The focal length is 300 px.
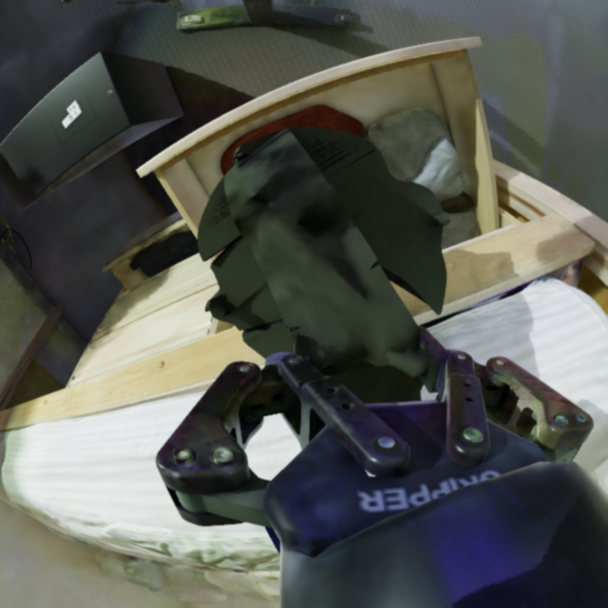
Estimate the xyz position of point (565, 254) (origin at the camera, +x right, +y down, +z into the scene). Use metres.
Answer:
(0.381, -0.073, 0.315)

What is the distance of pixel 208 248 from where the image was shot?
0.247 meters

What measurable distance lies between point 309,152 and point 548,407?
220mm

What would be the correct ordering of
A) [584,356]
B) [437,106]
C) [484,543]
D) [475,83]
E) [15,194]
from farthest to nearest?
[15,194], [437,106], [475,83], [584,356], [484,543]

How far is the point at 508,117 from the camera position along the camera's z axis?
0.946 meters

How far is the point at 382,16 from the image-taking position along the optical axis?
72.0 cm

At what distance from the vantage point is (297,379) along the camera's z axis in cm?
10.1

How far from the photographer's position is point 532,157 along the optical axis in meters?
1.055

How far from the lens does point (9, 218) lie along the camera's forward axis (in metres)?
1.038

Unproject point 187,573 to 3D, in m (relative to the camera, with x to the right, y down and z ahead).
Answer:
(-0.565, 1.309, 0.959)

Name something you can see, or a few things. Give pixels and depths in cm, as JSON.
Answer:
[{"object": "dark green garment", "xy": [306, 266], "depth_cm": 15.1}, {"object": "pale wooden furniture", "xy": [142, 336], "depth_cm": 75.5}, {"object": "computer", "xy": [77, 111], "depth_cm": 50.6}]

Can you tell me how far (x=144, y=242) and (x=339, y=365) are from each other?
1.096m

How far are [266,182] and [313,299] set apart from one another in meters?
0.077

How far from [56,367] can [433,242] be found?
77.99 inches

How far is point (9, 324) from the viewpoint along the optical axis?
1080mm

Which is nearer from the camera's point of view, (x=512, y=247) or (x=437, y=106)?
(x=512, y=247)

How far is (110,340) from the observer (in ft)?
2.752
